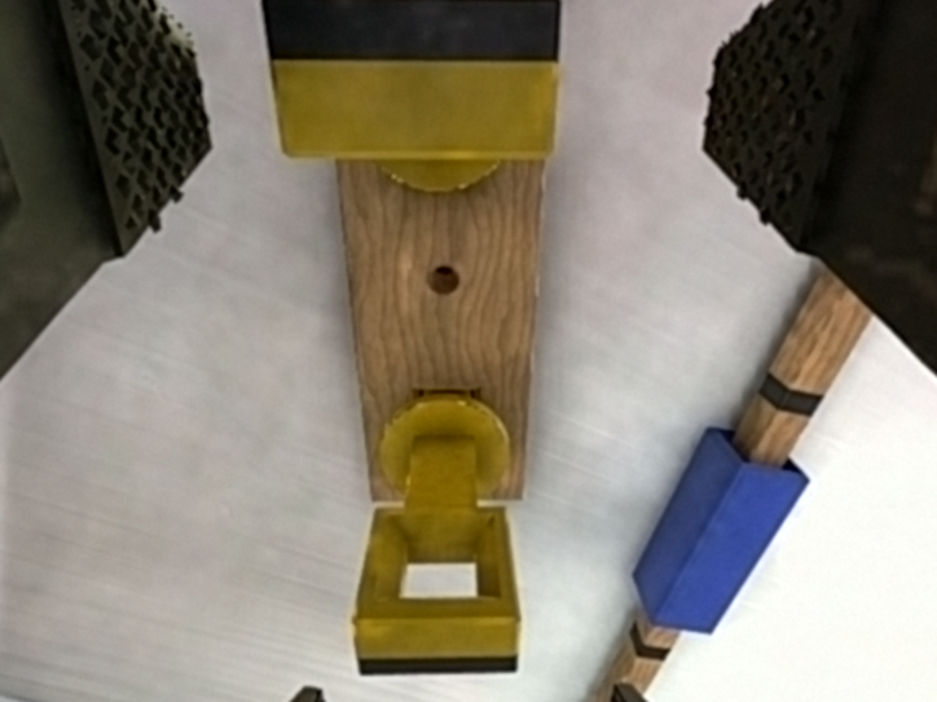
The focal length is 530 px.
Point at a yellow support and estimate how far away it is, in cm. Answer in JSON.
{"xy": [400, 634], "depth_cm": 11.3}
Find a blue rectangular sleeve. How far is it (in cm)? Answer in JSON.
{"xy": [693, 551], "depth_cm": 23.1}
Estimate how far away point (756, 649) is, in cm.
31.2
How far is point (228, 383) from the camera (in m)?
0.23
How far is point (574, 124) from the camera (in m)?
0.18
